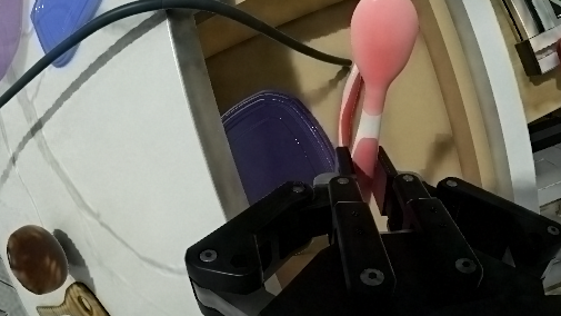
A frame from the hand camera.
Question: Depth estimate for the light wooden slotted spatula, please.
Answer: 0.248m

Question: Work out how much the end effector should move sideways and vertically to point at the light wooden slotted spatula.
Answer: left 0.314m, down 0.212m

